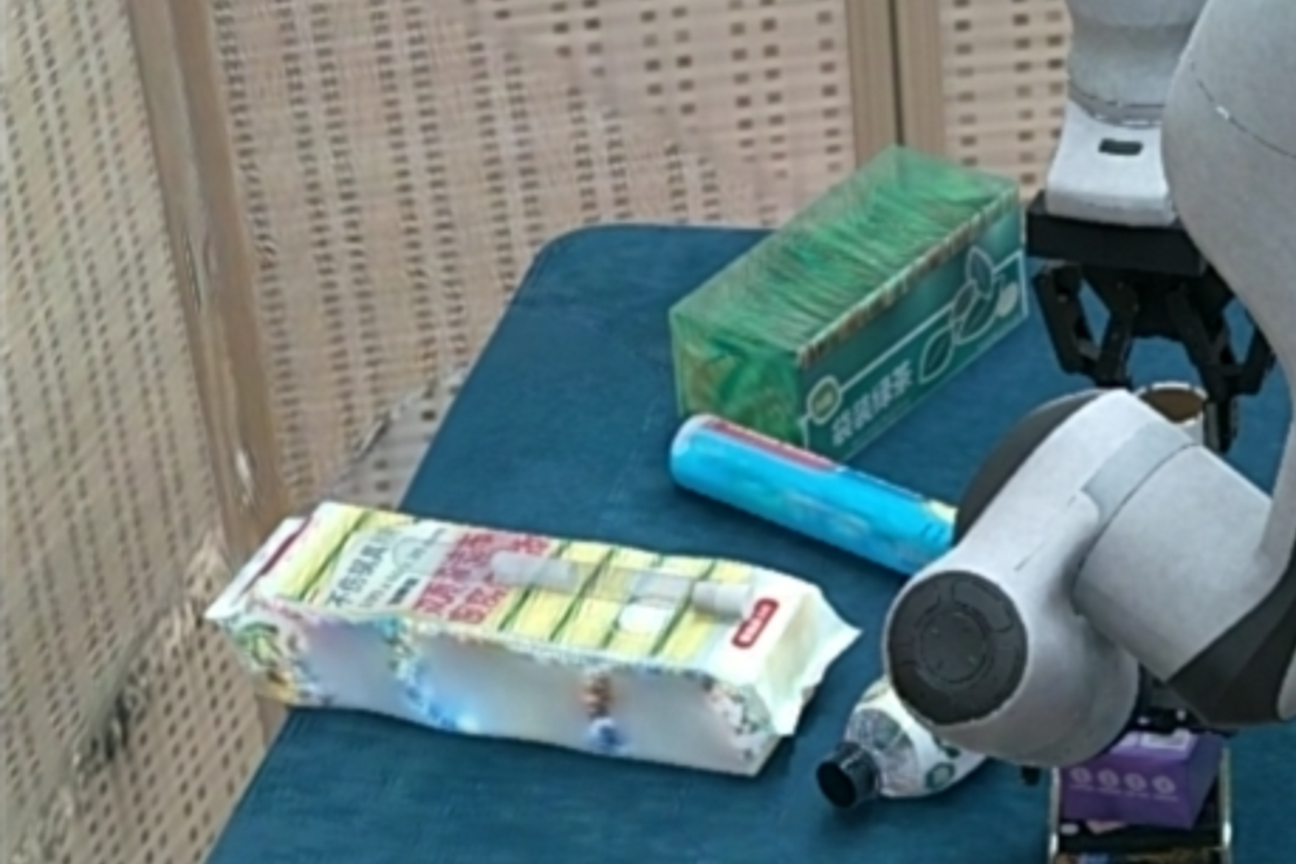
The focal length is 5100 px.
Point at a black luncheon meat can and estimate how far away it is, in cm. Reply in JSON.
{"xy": [1091, 854], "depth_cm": 264.3}
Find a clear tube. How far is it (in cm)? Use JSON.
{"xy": [563, 580], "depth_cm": 281.6}
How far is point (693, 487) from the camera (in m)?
3.034
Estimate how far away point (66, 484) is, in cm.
339.6
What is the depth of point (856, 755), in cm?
272.2
